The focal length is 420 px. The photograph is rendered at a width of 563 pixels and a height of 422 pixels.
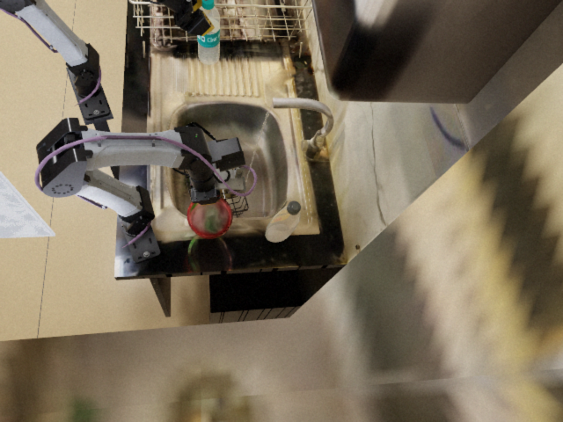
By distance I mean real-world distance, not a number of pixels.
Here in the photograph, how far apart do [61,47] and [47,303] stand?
117.8cm

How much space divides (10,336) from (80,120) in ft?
3.549

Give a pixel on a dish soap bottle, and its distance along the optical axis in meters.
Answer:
(273, 234), 1.108 meters

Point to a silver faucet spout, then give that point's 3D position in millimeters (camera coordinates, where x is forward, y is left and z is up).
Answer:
(281, 101), at (1065, 1, 275)

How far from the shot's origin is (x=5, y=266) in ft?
6.022

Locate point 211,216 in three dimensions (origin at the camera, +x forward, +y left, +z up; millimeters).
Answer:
(1096, 181, -15)

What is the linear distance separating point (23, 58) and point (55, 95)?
0.986 feet

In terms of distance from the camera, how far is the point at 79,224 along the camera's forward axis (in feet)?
6.444

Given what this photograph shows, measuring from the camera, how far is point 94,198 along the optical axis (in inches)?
34.45

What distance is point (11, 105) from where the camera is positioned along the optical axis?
2.150 m

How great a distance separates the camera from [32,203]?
1.966 meters

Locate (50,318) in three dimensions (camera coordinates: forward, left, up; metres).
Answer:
(1.783, 0.971, -0.453)

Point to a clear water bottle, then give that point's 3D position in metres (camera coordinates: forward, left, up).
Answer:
[209,51], at (1.161, 0.196, 0.437)

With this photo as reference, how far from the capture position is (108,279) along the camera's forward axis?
1888 mm

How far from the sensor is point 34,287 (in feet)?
5.975

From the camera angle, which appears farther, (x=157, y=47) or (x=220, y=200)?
(x=157, y=47)

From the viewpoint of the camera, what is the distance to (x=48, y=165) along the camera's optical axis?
746 mm

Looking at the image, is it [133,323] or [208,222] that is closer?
[208,222]

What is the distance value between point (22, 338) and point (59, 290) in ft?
0.738

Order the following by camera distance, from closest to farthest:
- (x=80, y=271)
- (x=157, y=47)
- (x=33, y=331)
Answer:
(x=157, y=47) < (x=33, y=331) < (x=80, y=271)
